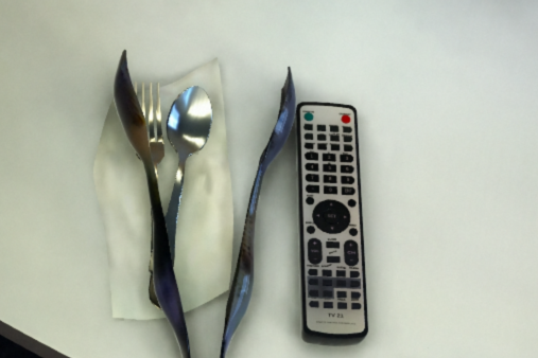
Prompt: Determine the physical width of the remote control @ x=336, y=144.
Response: 5.0 cm.

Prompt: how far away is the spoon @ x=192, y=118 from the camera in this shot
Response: 101.5 cm.

